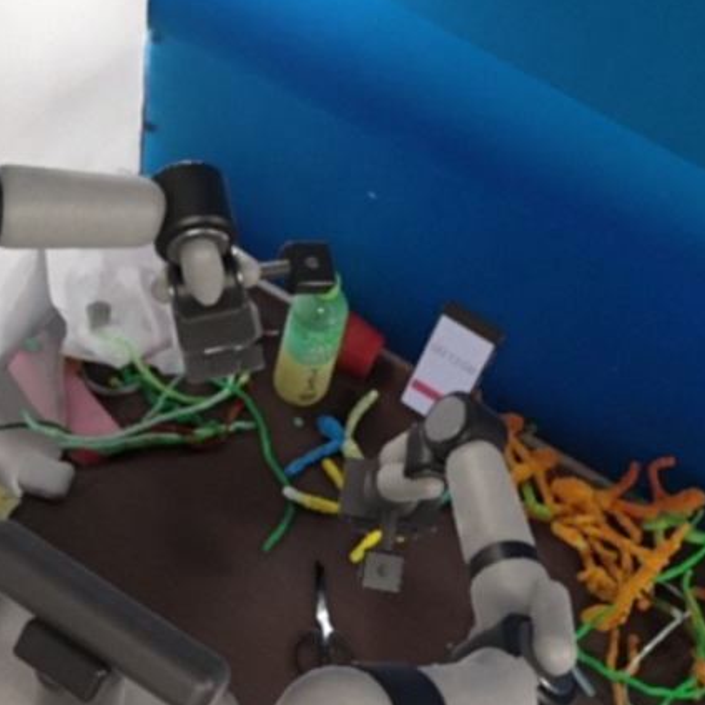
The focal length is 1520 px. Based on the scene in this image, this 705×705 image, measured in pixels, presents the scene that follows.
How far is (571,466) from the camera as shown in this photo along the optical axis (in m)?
1.780

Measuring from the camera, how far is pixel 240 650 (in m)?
1.591

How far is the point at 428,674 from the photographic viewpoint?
104.7 cm

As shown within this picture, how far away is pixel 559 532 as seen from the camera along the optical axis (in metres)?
1.702

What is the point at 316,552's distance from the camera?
1.670 meters

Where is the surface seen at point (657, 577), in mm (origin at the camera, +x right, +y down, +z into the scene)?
(330, 245, 1649)

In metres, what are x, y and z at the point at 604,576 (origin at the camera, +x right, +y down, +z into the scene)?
(0.276, 0.246, 1.666)

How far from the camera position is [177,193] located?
112.9 cm

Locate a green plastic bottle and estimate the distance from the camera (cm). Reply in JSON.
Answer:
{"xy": [296, 358], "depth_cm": 169.5}

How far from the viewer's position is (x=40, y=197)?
1079 millimetres

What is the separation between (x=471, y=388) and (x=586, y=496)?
0.582 feet

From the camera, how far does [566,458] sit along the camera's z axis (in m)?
1.784
